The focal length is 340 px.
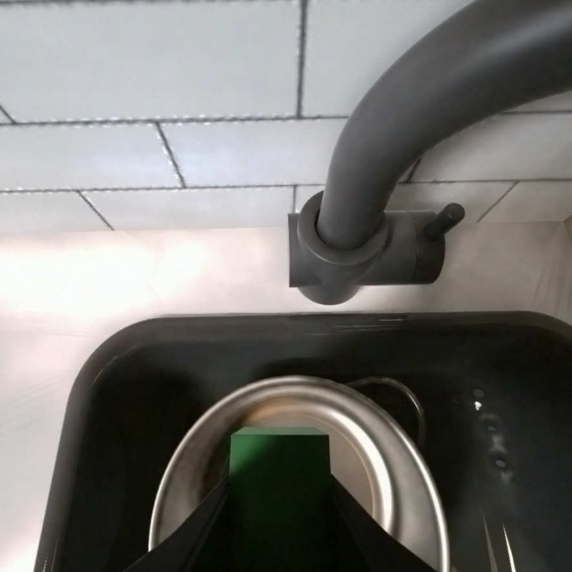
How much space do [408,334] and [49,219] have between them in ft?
0.61

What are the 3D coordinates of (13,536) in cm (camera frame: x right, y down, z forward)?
(-10.9, 9.9, 13.6)

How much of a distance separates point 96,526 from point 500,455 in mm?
204

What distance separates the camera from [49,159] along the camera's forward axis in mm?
130

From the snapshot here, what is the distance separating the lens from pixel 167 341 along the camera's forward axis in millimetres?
159

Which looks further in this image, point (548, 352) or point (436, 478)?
point (436, 478)

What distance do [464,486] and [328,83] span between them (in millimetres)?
212

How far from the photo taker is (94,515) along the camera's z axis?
14.6 centimetres

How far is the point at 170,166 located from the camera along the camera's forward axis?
135 millimetres

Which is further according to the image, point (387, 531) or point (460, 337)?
point (387, 531)

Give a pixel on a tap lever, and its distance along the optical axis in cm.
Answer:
[434,237], 13.0 cm

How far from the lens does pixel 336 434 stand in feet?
0.65

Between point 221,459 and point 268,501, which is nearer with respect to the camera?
point 268,501

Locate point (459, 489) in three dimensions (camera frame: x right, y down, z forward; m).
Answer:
(0.095, 0.111, 0.192)

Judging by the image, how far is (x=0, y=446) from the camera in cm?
14.6

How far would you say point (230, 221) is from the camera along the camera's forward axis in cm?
17.6

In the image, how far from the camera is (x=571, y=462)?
159mm

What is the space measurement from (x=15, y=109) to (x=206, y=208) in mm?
78

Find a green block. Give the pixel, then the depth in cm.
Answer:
(269, 544), 8.4 cm
